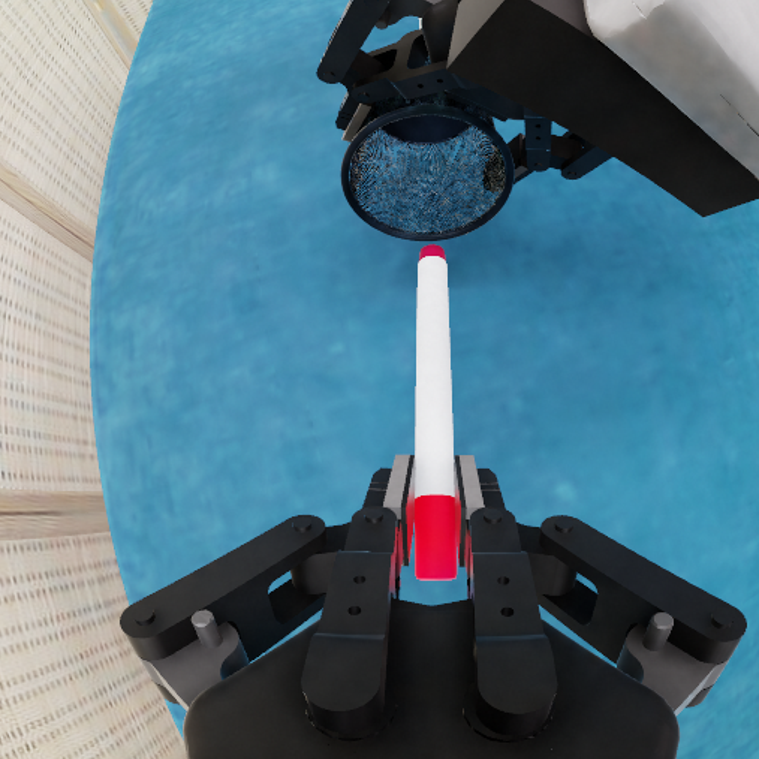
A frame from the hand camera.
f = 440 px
The TCP must translate sideways to align with the black pen cup near <442, 122>, by 4 millimetres to the right.
The gripper's remaining advance to be level with the black pen cup near <442, 122> is 173 millimetres.
Seen from the wrist camera, the black pen cup near <442, 122> sits off the gripper axis vertically, at 174 millimetres up.
